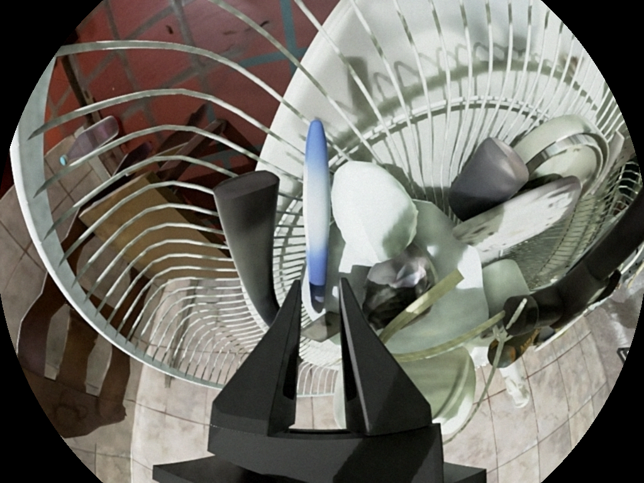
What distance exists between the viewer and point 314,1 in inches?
15.69

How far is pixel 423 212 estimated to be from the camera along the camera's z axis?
4.24 inches

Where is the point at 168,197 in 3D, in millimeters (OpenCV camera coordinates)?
(-324, -93, 394)

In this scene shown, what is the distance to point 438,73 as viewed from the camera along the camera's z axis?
69 millimetres

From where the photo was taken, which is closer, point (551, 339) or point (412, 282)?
point (412, 282)

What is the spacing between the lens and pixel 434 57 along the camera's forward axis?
0.210 ft

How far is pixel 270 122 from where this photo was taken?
0.710 meters

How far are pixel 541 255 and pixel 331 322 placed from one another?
0.812ft

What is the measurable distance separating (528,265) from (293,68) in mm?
777

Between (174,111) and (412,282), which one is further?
(174,111)

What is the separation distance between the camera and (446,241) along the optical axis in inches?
4.70

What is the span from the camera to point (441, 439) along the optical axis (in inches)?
1.62

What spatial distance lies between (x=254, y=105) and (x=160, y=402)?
1207mm

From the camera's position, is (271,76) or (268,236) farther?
(271,76)

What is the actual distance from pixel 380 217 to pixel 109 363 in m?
0.883

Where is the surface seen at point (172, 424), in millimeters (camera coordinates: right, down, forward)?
(-580, 711, 524)

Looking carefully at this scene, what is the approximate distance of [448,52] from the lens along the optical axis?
0.061 m
